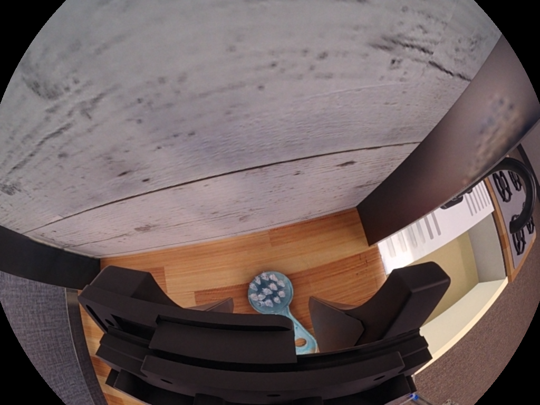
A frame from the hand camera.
Q1. What depth would a depth sensor at the camera report for the surface at <384, 269>?
A1. 0.18m

Q2. i need the depth for the surface at <308, 284>
A2. 0.18m

Q3. Between the surface at <275, 281> and the surface at <384, 269>, what's the distance?
A3. 0.12m

Q4. Please tell me the depth of the surface at <182, 291> as seen from the camera.
A4. 0.17m

